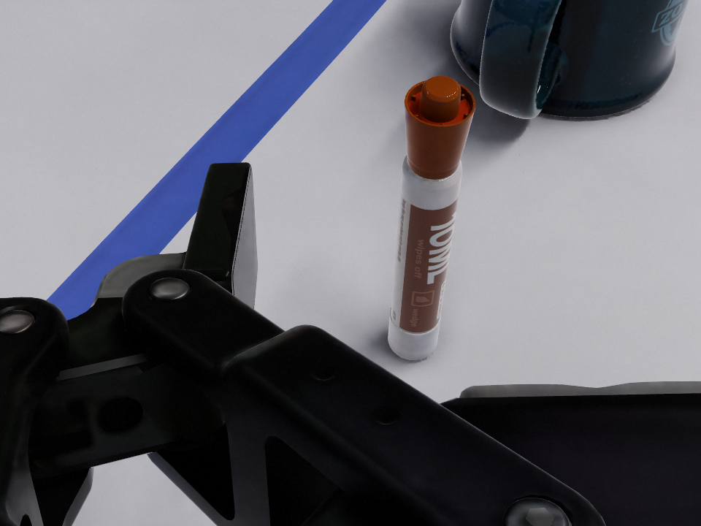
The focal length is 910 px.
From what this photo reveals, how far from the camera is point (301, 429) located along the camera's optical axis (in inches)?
3.47

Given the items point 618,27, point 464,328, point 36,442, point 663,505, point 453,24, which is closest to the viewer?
point 663,505

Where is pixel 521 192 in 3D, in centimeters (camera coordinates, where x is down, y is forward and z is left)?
(-2.9, 38.1, -7.1)

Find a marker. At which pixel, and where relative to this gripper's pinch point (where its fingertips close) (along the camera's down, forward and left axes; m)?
(422,303), offset (0.030, 0.130, 0.002)

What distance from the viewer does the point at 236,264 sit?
5.01 inches

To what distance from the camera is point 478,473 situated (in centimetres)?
8.1

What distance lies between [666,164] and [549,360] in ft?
0.382

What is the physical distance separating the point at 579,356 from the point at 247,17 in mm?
239

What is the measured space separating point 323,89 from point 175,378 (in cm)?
32.0

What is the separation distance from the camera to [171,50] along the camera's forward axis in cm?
43.6

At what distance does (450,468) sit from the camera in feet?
0.266

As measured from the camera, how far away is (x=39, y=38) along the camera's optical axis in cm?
44.2

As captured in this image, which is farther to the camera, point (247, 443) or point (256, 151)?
point (256, 151)

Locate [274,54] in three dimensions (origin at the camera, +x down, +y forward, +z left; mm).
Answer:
(-100, 435, 36)

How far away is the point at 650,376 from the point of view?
1.071 feet

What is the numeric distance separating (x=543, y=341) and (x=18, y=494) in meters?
0.266

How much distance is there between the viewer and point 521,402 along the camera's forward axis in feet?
0.325

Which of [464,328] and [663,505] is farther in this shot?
[464,328]
